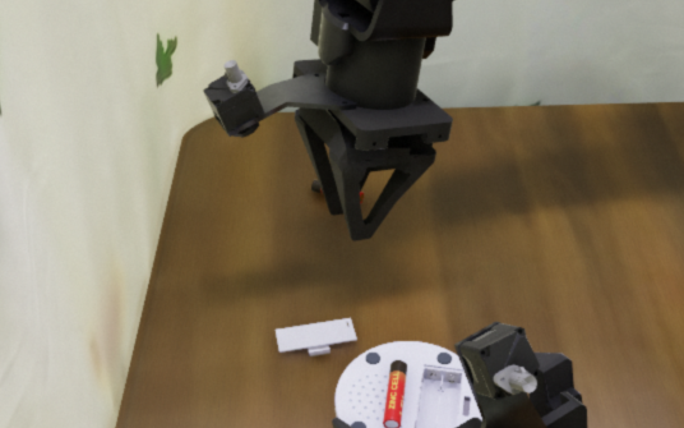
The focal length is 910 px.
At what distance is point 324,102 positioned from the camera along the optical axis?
537mm

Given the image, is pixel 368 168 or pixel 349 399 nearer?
pixel 349 399

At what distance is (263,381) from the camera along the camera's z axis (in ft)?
1.955

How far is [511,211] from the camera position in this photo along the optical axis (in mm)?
722

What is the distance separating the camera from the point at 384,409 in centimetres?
51.4

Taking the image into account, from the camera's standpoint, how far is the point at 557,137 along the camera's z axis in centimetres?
79.9

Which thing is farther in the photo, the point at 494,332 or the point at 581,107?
the point at 581,107

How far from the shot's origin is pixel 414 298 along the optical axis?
2.134 feet

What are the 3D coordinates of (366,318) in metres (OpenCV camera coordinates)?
(0.017, 0.073, 0.636)

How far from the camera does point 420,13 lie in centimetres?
51.0

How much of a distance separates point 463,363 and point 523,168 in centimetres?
38.1

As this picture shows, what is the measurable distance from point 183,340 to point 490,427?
272mm

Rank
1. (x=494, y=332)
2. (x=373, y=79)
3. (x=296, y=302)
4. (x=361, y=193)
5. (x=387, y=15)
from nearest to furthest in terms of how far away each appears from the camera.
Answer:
(x=494, y=332) → (x=387, y=15) → (x=373, y=79) → (x=296, y=302) → (x=361, y=193)

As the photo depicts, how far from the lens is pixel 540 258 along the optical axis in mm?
678

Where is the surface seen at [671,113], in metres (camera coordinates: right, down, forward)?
(0.300, -0.092, 0.823)

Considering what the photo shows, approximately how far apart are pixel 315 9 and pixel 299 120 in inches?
2.88

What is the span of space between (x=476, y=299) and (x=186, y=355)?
20.6 centimetres
